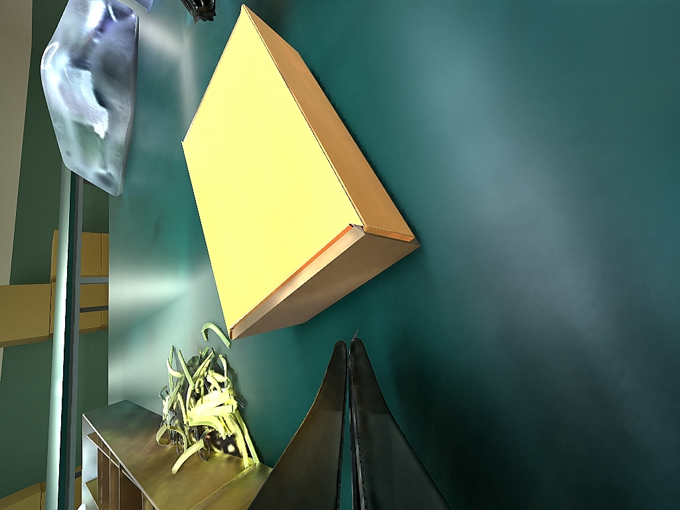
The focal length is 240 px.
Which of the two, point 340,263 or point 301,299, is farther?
point 301,299

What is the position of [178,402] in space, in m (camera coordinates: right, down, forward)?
(-0.189, 0.173, 0.282)

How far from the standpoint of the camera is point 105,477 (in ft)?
1.184

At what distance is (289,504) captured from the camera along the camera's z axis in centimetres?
4.1

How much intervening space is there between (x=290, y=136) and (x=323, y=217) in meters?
0.047

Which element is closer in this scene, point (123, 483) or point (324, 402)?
point (324, 402)

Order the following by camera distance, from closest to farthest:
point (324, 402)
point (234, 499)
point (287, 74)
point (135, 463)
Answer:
point (324, 402) → point (287, 74) → point (234, 499) → point (135, 463)

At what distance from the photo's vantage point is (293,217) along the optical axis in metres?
0.110

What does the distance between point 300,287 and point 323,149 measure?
0.061 m

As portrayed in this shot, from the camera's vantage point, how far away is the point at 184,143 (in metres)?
0.199

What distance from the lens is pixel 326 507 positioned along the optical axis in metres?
0.041

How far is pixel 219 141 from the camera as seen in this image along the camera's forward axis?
160 millimetres

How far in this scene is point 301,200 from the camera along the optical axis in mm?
108

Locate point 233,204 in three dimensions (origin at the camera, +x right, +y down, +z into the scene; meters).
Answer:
(-0.064, -0.031, 0.145)

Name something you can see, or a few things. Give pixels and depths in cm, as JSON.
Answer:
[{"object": "cardboard box", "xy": [240, 134], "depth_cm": 14.3}]

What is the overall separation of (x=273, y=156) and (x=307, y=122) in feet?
0.085

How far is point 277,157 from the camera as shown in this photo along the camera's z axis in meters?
0.120

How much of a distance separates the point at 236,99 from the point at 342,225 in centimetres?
12.0
